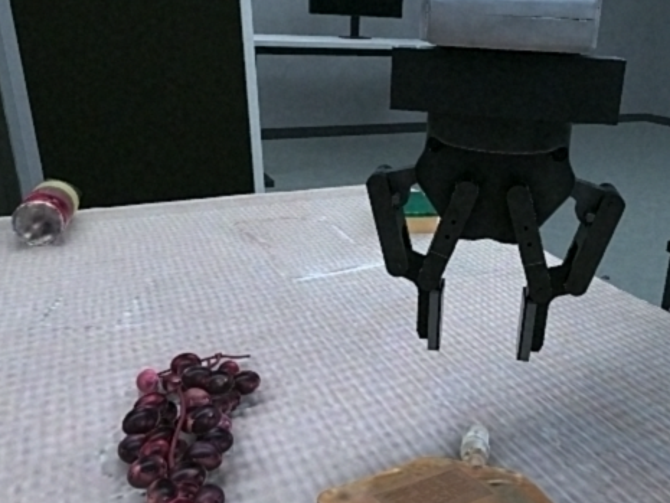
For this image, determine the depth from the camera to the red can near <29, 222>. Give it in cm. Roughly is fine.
72 centimeters

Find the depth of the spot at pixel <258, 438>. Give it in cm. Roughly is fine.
41 centimeters

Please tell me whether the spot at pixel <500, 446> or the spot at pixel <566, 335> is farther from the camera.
The spot at pixel <566, 335>

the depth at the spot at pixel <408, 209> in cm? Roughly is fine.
77 centimeters

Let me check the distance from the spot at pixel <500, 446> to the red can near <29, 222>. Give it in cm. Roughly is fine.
56 centimeters

